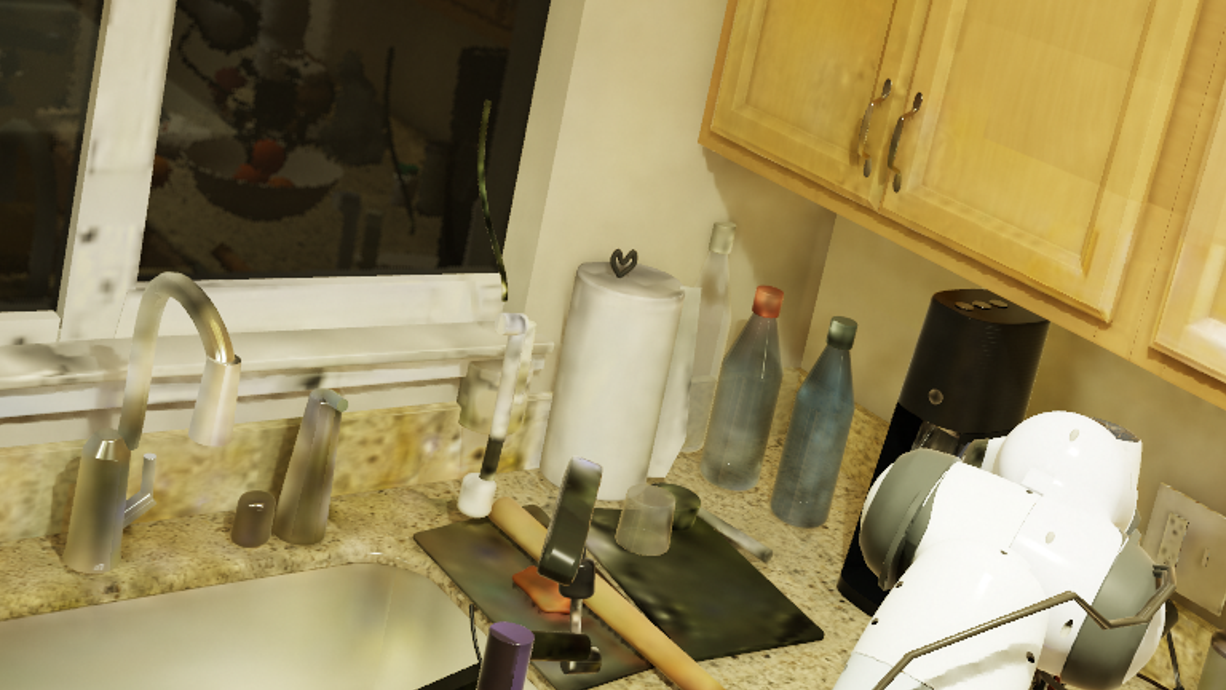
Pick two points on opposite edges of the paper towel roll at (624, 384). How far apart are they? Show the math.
Actual size ≈ 32.6 cm
Edge pixels: (603, 501), (647, 265)
Apparent size = √((647 - 603)² + (501 - 265)²) = 240 px
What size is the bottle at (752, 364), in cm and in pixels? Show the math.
Actual size ≈ 30.3 cm
Edge pixels: (724, 490), (771, 285)
Apparent size = √((771 - 724)² + (490 - 285)²) = 210 px
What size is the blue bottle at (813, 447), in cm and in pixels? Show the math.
Actual size ≈ 30.3 cm
Edge pixels: (794, 526), (846, 317)
Apparent size = √((846 - 794)² + (526 - 317)²) = 215 px
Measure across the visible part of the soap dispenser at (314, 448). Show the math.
Actual size ≈ 19.5 cm
Edge pixels: (295, 544), (327, 388)
Apparent size = √((327 - 295)² + (544 - 388)²) = 159 px
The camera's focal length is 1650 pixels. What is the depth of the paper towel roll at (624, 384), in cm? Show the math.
Depth = focal length × actual size / apparent size = 1650 × 32.6 / 240 = 224.1 cm
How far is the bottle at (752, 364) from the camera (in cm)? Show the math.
Depth = focal length × actual size / apparent size = 1650 × 30.3 / 210 = 238.1 cm
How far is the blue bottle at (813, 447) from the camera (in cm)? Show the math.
Depth = focal length × actual size / apparent size = 1650 × 30.3 / 215 = 232.5 cm
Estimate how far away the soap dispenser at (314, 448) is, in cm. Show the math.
Depth = focal length × actual size / apparent size = 1650 × 19.5 / 159 = 202.4 cm
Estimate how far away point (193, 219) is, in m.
1.984
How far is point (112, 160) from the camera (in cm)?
187.6
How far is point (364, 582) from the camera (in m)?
2.014
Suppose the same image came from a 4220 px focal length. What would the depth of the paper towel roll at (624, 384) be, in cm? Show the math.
Depth = focal length × actual size / apparent size = 4220 × 32.6 / 240 = 573.2 cm
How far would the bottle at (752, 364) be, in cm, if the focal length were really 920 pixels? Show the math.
Depth = focal length × actual size / apparent size = 920 × 30.3 / 210 = 132.7 cm
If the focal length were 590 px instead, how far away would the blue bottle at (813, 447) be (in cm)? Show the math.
Depth = focal length × actual size / apparent size = 590 × 30.3 / 215 = 83.1 cm
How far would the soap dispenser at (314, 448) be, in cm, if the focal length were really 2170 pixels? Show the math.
Depth = focal length × actual size / apparent size = 2170 × 19.5 / 159 = 266.1 cm
